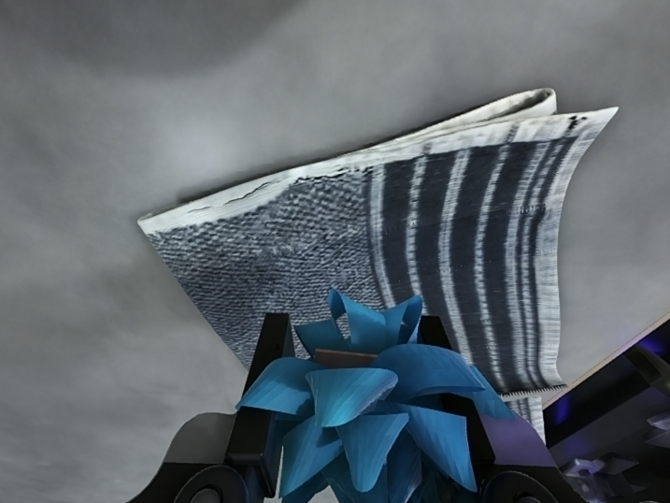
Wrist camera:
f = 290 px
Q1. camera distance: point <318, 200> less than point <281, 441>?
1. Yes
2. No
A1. 2.

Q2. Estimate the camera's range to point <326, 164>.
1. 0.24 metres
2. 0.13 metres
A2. 2.

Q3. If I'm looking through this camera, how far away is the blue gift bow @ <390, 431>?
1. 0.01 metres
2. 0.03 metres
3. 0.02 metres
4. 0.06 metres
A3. 4.

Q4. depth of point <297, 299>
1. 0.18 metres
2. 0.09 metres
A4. 1.

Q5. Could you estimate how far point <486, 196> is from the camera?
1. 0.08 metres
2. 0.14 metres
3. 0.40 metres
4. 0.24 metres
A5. 2.

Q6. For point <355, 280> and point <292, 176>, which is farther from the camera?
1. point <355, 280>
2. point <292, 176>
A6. 1.

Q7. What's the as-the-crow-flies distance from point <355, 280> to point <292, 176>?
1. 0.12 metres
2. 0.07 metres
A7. 2.

